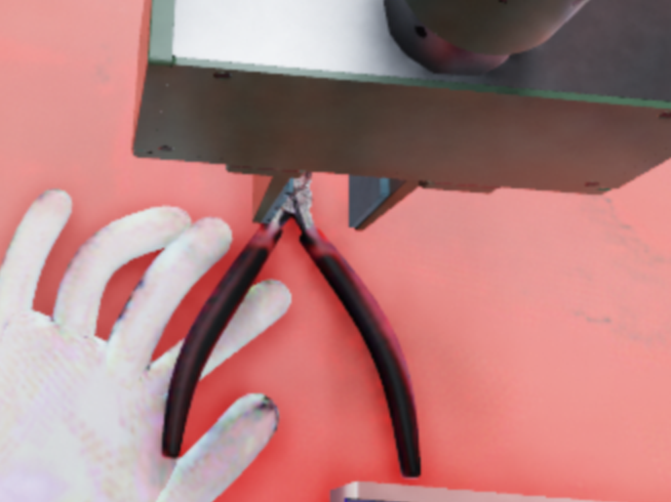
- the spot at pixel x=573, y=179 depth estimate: 32.0 cm
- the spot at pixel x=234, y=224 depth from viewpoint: 42.7 cm
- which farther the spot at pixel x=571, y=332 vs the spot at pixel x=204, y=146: the spot at pixel x=571, y=332
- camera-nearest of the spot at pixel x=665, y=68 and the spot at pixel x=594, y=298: the spot at pixel x=665, y=68
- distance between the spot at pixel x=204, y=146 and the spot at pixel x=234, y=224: 13.8 cm
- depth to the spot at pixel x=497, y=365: 43.8 cm
